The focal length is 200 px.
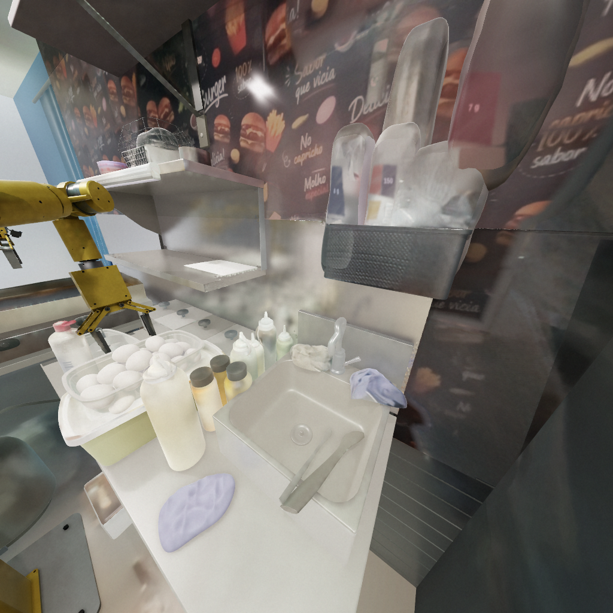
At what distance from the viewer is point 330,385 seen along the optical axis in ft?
1.782

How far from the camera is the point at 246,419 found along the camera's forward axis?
0.485 meters

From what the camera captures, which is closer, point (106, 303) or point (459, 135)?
point (459, 135)

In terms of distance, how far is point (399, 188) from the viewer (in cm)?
31.2

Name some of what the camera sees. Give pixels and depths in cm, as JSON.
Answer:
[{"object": "pale lavender cloth", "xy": [366, 387], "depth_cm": 46.6}, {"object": "large pale yellow bottle", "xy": [178, 412], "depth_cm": 37.1}, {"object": "dark grey woven basket", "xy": [427, 269], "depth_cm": 31.8}, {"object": "pale green plastic tub", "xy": [109, 452], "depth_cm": 41.2}]

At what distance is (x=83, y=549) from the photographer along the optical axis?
83.3cm

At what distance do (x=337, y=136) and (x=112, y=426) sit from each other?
683 millimetres

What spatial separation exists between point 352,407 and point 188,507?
0.385 meters

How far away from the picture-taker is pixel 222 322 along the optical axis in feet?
2.719

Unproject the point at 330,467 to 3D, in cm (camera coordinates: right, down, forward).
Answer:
(4.1, 28.2, 34.4)

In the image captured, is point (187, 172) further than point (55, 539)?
No

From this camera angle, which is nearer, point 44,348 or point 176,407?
point 176,407

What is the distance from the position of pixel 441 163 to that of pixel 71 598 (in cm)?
172.1

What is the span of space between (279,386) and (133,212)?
3.048 ft

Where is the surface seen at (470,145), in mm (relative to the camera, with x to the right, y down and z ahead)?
(210, -207, 252)

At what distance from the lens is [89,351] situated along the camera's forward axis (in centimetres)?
56.5

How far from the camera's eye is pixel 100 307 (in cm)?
50.1

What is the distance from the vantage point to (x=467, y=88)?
9.45 inches
